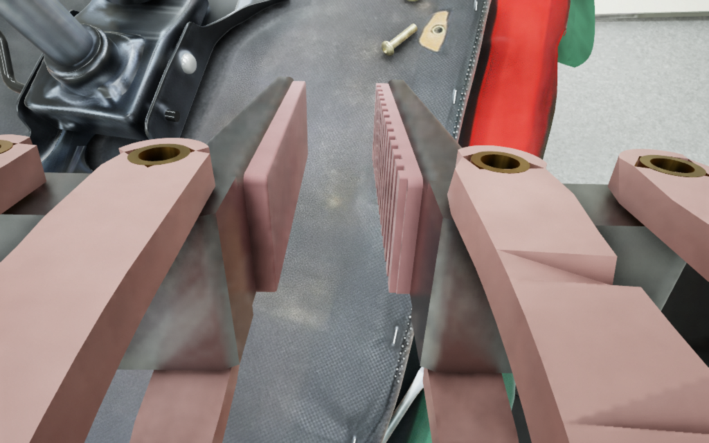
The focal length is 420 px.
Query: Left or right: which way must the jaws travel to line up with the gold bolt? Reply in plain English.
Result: Right, I think.
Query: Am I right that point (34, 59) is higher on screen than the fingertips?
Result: Yes.
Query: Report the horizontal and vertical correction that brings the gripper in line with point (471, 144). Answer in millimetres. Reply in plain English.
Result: Go 101 mm right and 87 mm down.
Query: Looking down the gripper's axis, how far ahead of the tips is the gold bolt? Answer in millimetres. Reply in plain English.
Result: It's 221 mm.
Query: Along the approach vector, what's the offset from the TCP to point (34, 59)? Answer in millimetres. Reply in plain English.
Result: 255 mm.
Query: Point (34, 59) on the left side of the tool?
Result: Yes.
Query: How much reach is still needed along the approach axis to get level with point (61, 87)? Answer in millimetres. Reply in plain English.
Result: Approx. 170 mm.
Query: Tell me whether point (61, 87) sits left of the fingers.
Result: Yes.
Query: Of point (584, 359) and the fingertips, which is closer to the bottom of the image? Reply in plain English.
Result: Point (584, 359) is closer to the bottom edge than the fingertips.
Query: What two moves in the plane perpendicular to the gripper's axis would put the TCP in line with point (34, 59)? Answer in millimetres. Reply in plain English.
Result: In the gripper's frame, pointing the fingers straight at point (34, 59) calls for a shift of 249 mm left and 26 mm down.
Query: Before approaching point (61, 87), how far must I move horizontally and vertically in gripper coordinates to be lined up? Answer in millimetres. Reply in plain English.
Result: Move the gripper 179 mm left and 29 mm down.
